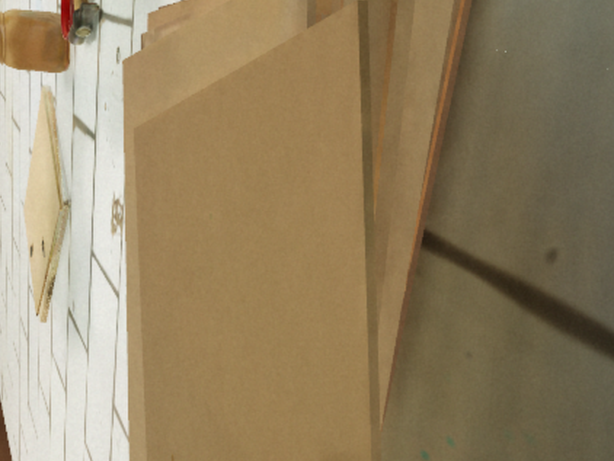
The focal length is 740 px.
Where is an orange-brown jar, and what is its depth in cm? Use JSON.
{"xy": [47, 53], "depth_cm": 90.4}
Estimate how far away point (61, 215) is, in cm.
98.3
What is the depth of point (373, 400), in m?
0.188
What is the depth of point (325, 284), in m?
0.206
